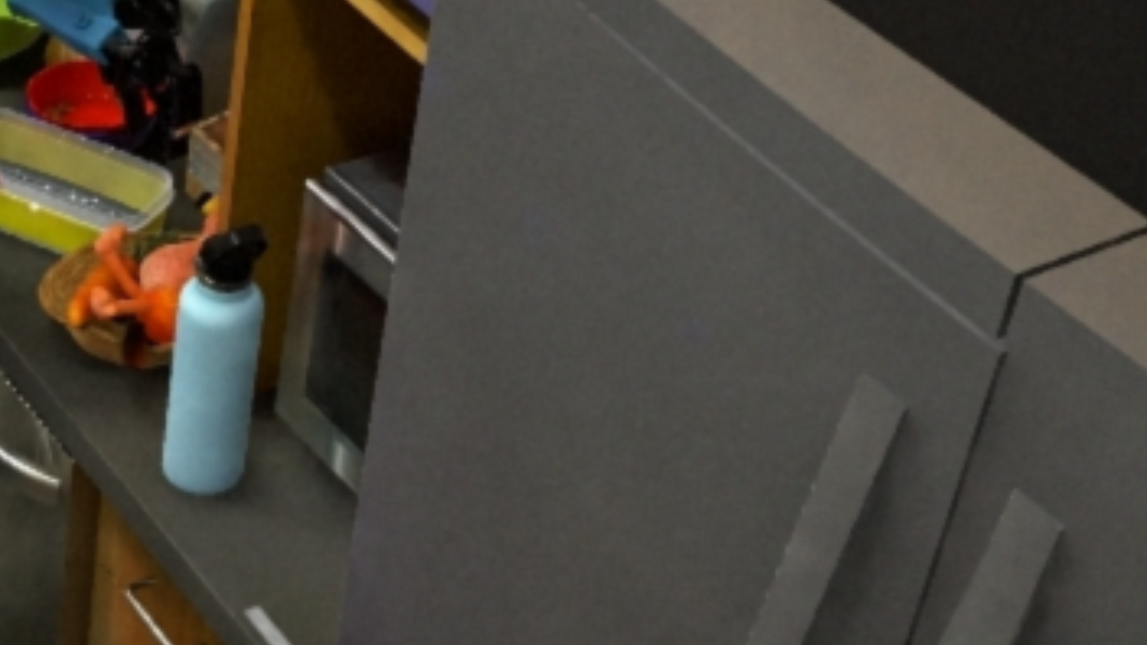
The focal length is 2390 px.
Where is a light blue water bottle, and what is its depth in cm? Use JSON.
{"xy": [219, 369], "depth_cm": 204.6}
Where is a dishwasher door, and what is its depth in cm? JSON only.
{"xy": [8, 532], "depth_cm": 235.5}
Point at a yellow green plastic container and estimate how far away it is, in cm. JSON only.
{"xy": [30, 197], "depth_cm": 235.9}
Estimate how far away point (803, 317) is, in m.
1.03
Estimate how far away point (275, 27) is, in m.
2.03
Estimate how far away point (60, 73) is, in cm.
259.6
